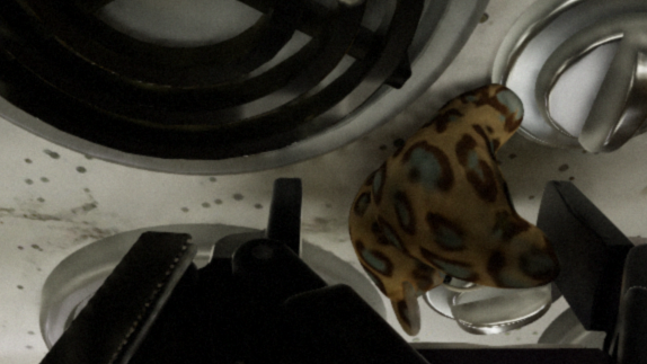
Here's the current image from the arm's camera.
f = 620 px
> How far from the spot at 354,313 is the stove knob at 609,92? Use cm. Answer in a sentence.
The segment joining the stove knob at 609,92 and the spot at 354,313 has a length of 8.7 centimetres.
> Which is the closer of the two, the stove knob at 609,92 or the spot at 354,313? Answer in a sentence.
In this photo, of the stove knob at 609,92 and the spot at 354,313, the one closer to the camera is the spot at 354,313.
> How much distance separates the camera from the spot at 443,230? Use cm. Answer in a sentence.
The distance between the lens and the spot at 443,230 is 13.6 centimetres.
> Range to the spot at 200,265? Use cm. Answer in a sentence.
The depth of the spot at 200,265 is 19.9 centimetres.
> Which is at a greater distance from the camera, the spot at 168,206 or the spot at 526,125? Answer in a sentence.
Of the spot at 168,206 and the spot at 526,125, the camera is farther from the spot at 168,206.
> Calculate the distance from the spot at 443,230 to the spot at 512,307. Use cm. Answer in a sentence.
The actual distance between the spot at 443,230 and the spot at 512,307 is close to 9.0 centimetres.
